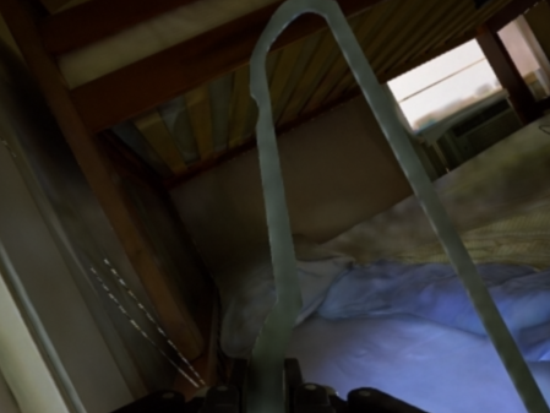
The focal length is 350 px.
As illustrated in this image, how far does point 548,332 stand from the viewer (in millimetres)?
370

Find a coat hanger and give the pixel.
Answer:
(263,379)

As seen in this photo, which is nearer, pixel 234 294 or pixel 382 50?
pixel 234 294

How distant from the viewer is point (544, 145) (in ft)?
4.657

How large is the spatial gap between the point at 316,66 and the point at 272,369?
3.703ft

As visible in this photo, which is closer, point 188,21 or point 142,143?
point 188,21

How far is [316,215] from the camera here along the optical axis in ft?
6.075

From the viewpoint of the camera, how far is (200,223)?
174.1cm

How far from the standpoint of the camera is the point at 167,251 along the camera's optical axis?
169.3 centimetres

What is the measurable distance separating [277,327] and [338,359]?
1.795ft

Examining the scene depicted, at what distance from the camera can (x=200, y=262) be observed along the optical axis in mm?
1647

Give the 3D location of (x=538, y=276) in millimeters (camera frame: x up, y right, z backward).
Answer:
(-84, 316, -427)

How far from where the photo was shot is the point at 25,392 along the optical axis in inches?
15.50

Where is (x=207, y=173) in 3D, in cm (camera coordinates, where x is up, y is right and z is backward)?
(17.1, -34.9, -176.7)

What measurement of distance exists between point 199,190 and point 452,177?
49.65 inches

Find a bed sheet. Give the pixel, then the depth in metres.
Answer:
[388, 291], 0.780 metres

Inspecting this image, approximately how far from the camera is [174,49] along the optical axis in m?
0.700

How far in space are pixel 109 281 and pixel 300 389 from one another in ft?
2.329

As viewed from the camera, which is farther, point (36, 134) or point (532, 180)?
point (532, 180)
